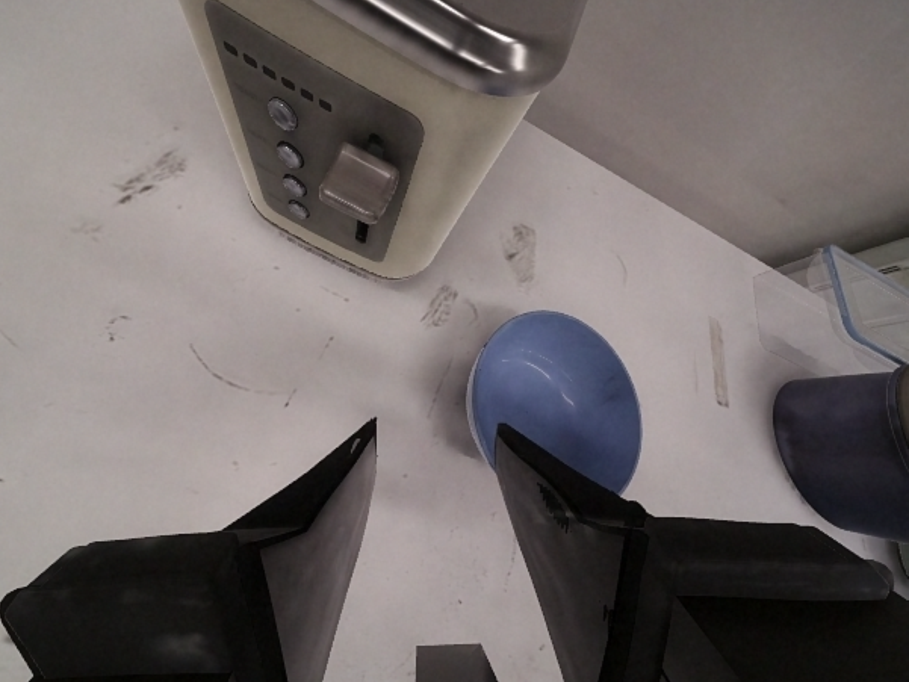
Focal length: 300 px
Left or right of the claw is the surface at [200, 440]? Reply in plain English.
I'm going with left.
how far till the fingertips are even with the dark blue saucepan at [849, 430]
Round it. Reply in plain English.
0.14 m.
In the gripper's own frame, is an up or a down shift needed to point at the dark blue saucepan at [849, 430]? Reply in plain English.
Move down.
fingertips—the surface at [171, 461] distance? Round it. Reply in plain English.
It's 0.17 m.
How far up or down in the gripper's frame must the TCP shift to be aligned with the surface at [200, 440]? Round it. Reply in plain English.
It's 0.04 m down in the gripper's frame.
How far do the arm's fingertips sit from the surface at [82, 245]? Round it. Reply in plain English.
My estimate: 0.26 m.
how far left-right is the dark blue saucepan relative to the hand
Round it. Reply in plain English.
It comes to 0.40 m right.
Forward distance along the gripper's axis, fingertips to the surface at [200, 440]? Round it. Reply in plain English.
About 0.06 m, forward only.
